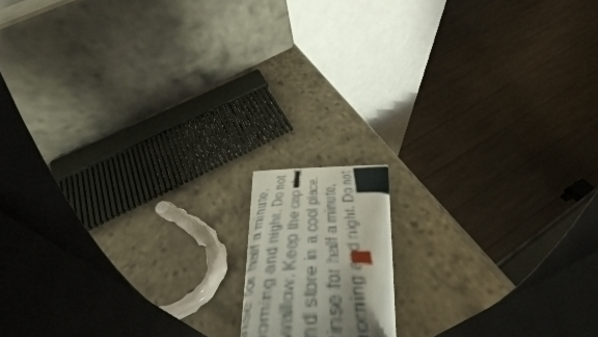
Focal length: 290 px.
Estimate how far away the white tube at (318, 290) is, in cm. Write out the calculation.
Physical size: about 4.8 cm
Opposite edges: (244, 290), (393, 290)
Size in pixels = 393 - 244 = 149 px
Distance from the camera = focal length * physical size / size in pixels = 290 * 4.8 / 149 = 9.3 cm
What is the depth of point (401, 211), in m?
0.150
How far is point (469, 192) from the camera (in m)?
1.029
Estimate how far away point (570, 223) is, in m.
0.251
